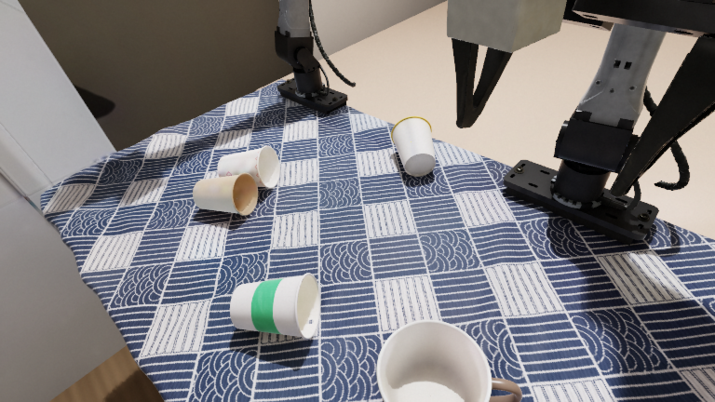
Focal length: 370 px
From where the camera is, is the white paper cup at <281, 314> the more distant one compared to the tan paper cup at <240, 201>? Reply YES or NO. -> NO.
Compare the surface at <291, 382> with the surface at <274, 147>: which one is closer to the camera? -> The surface at <291, 382> and the surface at <274, 147> differ in depth, and the closer of them is the surface at <291, 382>.
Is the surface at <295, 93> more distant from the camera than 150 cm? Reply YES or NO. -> NO.
